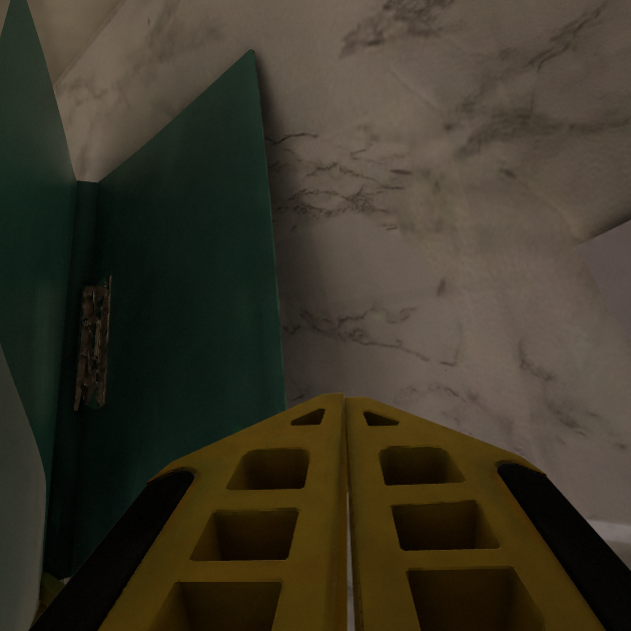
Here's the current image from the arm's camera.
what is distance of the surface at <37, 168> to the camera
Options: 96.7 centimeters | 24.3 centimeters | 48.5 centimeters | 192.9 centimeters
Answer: 24.3 centimeters
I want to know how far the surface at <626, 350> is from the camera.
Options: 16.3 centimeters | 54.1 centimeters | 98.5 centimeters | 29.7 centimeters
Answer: 16.3 centimeters
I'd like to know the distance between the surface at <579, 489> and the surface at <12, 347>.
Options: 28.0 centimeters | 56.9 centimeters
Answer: 28.0 centimeters
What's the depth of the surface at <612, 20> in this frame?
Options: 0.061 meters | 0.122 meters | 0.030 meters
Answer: 0.122 meters
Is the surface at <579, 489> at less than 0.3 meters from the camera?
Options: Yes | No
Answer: Yes
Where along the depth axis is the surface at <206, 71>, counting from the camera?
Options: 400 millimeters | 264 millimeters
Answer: 264 millimeters
